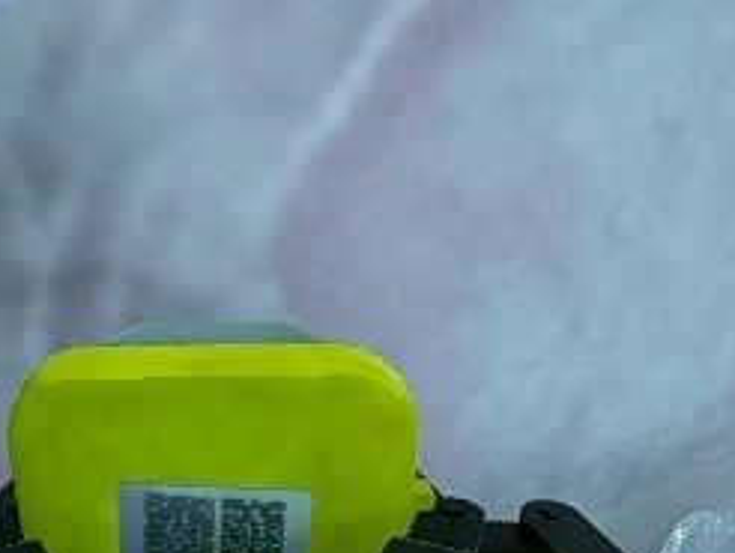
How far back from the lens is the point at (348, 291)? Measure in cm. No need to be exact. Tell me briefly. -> 22cm from the camera.
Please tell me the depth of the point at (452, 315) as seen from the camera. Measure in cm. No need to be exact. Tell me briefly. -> Approximately 24cm.
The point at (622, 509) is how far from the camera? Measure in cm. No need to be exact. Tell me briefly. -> Roughly 32cm.
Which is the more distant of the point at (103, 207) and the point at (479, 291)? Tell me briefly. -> The farther one is the point at (479, 291).
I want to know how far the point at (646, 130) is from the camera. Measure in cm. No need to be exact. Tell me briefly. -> About 22cm from the camera.
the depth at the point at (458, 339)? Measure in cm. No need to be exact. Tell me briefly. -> I'd say 24cm.
